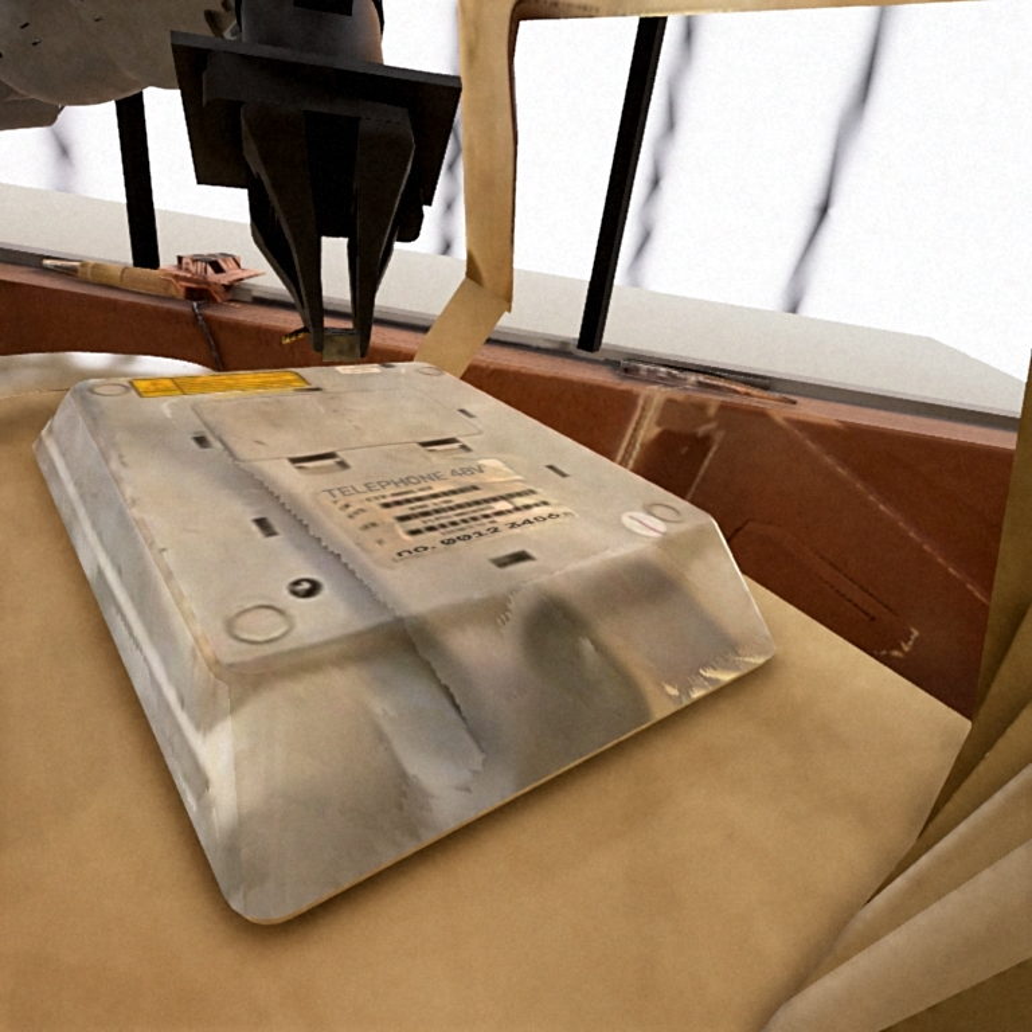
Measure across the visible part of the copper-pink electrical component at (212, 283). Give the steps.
Actual size: about 5.7 cm
Edges: (211, 252), (214, 303)
Size in the image = sqrt((214 - 211)^2 + (303 - 252)^2) = 51 px
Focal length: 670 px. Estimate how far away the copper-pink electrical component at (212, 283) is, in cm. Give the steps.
Distance from the camera = focal length * actual size / size in the image = 670 * 5.7 / 51 = 74.9 cm
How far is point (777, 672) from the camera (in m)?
0.22
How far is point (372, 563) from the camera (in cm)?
17.9
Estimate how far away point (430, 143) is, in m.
0.28
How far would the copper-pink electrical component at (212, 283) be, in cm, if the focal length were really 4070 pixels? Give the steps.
Distance from the camera = focal length * actual size / size in the image = 4070 * 5.7 / 51 = 454.9 cm
